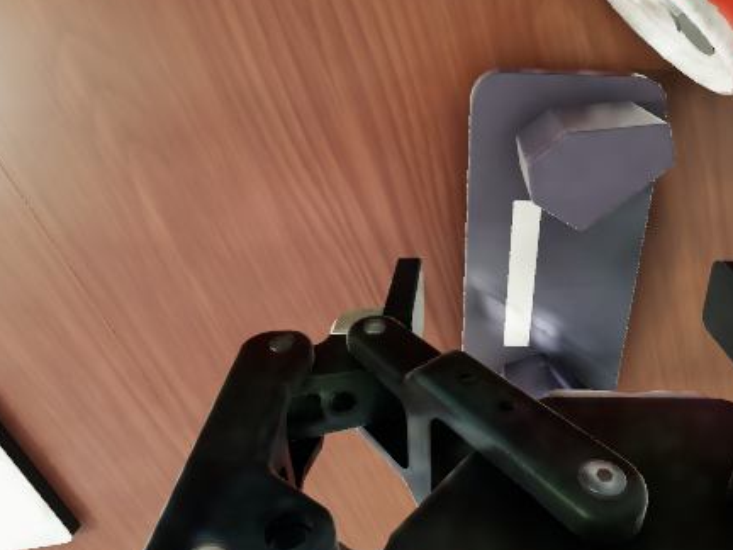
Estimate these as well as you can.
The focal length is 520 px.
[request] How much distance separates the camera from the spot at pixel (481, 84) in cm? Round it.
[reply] 15
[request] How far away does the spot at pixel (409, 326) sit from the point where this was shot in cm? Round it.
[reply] 12
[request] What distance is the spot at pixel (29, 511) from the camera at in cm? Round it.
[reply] 28
